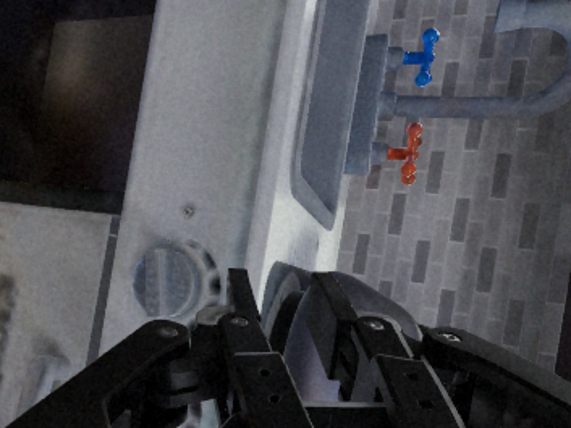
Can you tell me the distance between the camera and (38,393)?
0.249 metres

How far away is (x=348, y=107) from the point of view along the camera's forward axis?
450 mm

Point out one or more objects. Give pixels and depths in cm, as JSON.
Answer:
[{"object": "sink basin", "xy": [329, 33], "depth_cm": 46.4}, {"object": "faucet", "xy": [544, 15], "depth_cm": 40.6}, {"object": "hob knob", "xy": [177, 288], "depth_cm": 25.5}]

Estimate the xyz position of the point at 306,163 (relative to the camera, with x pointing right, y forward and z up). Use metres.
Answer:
(0.012, 0.447, 0.042)

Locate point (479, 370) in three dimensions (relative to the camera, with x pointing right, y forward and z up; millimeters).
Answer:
(44, 120, -38)

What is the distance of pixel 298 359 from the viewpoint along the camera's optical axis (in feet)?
0.817

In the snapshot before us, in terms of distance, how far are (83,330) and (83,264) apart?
0.144ft

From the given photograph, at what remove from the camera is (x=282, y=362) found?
0.333 ft

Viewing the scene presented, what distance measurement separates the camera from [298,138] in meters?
0.273

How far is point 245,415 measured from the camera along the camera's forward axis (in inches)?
3.47

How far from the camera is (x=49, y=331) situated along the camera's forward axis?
0.286m

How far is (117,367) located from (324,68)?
402 millimetres

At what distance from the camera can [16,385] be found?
28.4cm
